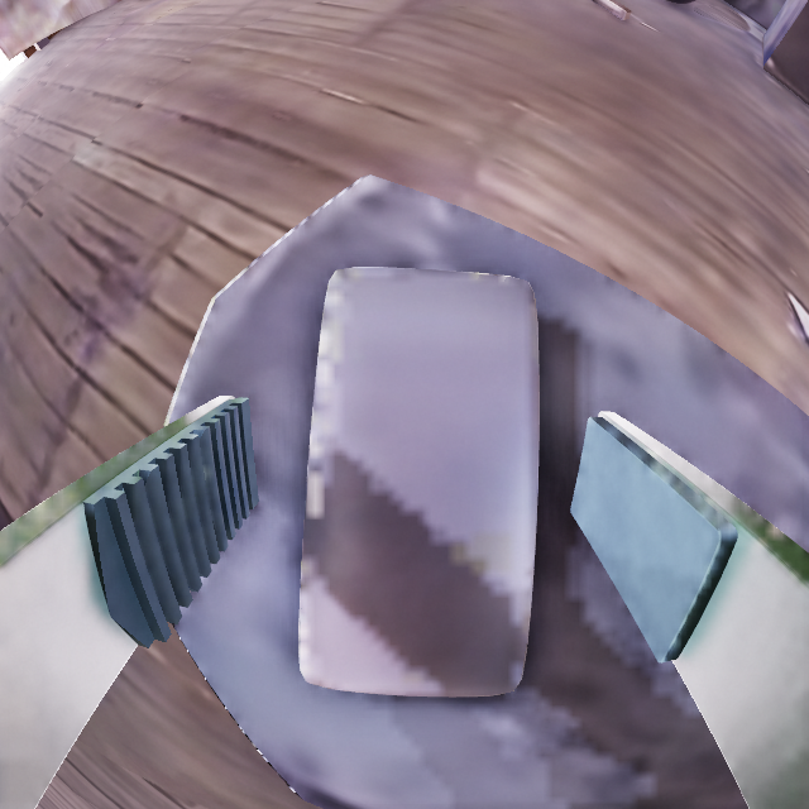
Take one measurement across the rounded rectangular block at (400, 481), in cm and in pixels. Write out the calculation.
Real span ≈ 5.1 cm
Opposite edges: (307, 475), (538, 490)
Span in pixels = √((538 - 307)² + (490 - 475)²) = 231 px
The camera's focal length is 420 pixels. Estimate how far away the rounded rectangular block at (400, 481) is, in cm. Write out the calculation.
Depth = focal length × real span / span in pixels = 420 × 5.1 / 231 = 9.3 cm
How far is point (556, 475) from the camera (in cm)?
9.9
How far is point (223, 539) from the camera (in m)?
0.07
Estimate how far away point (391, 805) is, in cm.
7.9
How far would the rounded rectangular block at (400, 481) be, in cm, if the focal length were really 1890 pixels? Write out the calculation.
Depth = focal length × real span / span in pixels = 1890 × 5.1 / 231 = 41.7 cm
